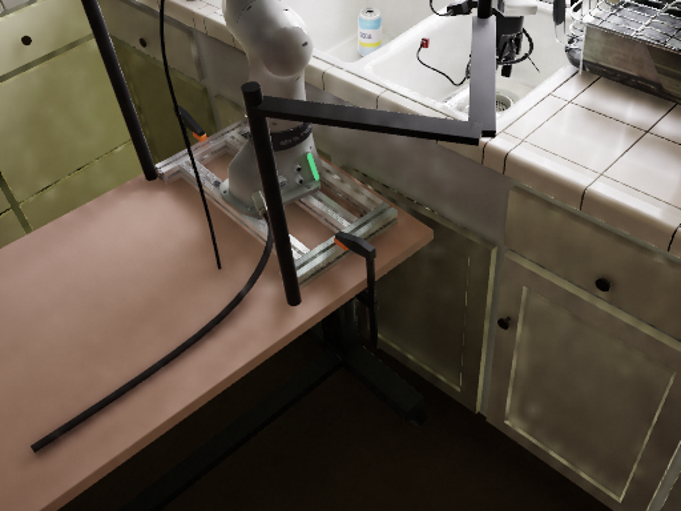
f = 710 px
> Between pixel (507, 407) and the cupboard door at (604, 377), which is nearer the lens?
the cupboard door at (604, 377)
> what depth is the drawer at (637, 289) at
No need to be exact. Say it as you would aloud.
one hundred nineteen centimetres
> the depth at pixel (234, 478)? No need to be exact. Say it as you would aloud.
one hundred eighty-eight centimetres
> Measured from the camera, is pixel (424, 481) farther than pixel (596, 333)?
yes
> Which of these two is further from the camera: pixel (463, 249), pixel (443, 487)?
pixel (443, 487)
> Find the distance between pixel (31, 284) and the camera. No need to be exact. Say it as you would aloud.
one hundred forty centimetres
